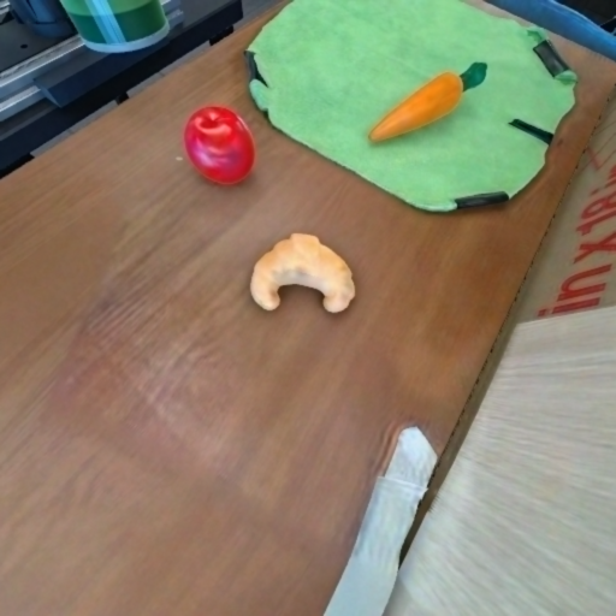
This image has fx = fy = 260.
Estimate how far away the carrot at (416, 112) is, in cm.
22.1
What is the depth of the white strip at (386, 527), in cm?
12.4
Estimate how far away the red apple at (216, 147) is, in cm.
16.5
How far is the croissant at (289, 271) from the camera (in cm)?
16.1
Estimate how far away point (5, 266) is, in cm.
16.1
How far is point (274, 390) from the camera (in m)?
0.15
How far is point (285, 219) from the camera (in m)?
0.19
